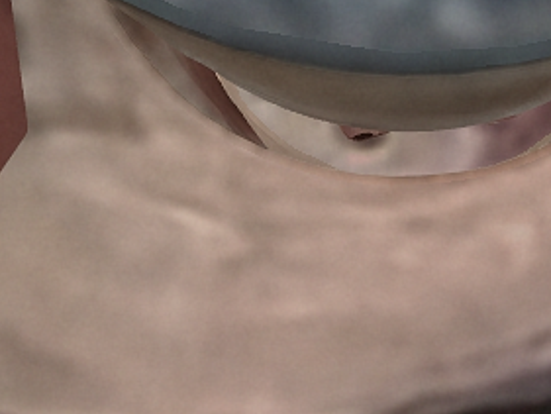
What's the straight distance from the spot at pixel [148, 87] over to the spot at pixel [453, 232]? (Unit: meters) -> 0.054 m
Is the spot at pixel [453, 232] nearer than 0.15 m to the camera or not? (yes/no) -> No
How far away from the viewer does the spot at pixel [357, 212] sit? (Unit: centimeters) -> 20.3 cm
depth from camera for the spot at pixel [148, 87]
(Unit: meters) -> 0.209 m
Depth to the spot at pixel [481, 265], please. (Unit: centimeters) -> 19.2 cm
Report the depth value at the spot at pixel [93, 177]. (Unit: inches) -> 8.0 in
